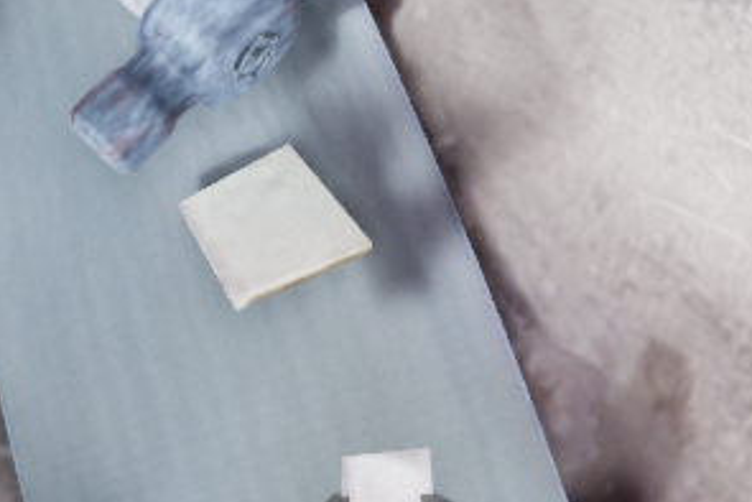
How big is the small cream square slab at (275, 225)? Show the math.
Real size ≈ 3.4 cm
Edge pixels: (244, 168), (305, 281)
Size in the image = sqrt((305 - 244)^2 + (281 - 168)^2) = 128 px
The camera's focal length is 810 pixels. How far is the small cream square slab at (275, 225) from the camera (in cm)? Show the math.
Depth = focal length * real size / size in the image = 810 * 3.4 / 128 = 21.5 cm
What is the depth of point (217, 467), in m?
0.203
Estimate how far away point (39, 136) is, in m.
0.227
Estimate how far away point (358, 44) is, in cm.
22.8
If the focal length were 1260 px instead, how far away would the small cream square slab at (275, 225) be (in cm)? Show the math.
Depth = focal length * real size / size in the image = 1260 * 3.4 / 128 = 33.5 cm
